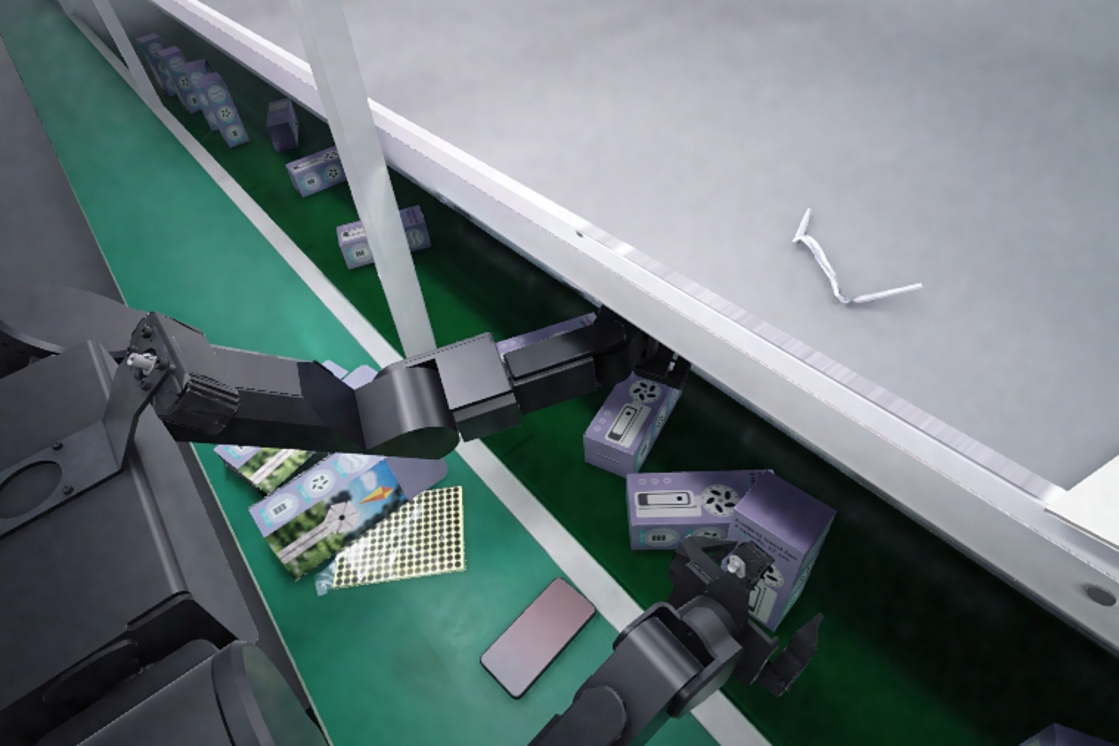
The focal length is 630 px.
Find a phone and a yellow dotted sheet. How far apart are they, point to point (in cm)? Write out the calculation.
Phone: at (536, 634), depth ≈ 77.9 cm
Yellow dotted sheet: at (400, 551), depth ≈ 89.1 cm
Difference across the image ≈ 19.9 cm
Depth difference = 89.1 − 77.9 = 11.2 cm
Straight-line distance = √(difference across the image² + depth difference²) = √(19.9² + 11.2²) = 22.8 cm
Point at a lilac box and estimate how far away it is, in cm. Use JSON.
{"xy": [213, 89], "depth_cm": 185.8}
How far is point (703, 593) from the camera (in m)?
0.593
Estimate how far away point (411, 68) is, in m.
0.796
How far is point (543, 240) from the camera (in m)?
0.550
